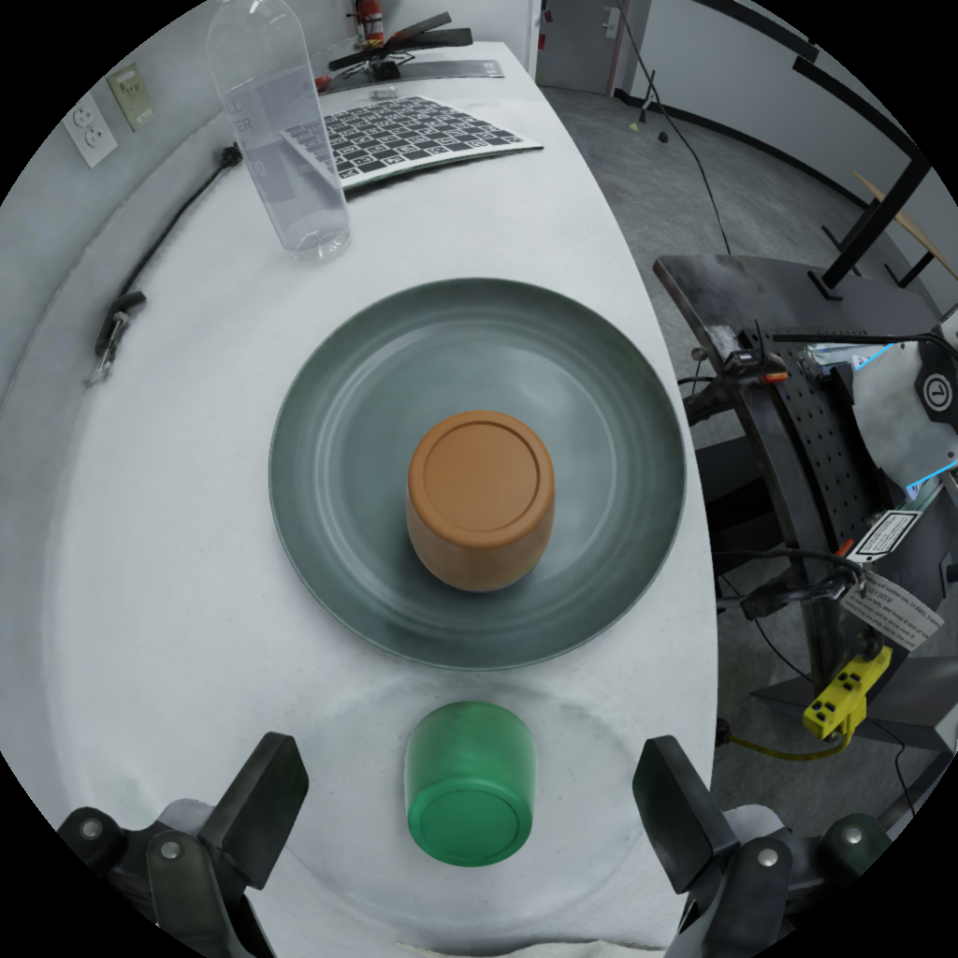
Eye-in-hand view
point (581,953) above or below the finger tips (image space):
Below.
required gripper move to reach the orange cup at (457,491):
1 centimetre left, 6 centimetres up, 5 centimetres forward.
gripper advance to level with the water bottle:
8 centimetres.
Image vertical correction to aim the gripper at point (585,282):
Up.
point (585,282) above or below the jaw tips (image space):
Above.
